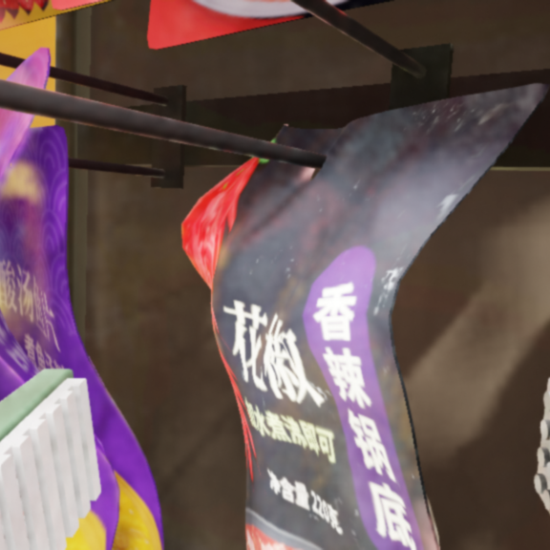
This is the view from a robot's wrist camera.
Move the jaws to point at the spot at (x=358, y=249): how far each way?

Lining up the fingers on the spot at (x=358, y=249) means moving them 0.009 metres right and 0.021 metres up.

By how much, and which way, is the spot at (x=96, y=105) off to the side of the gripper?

The horizontal offset in the image from the tool tip to the spot at (x=96, y=105) is 0.045 metres left.

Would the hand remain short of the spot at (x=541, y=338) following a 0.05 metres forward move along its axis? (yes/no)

Yes

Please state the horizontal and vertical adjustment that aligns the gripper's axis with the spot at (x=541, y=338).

In gripper coordinates, pointing the fingers straight at the spot at (x=541, y=338) calls for a shift of 0.088 metres right and 0.032 metres down.

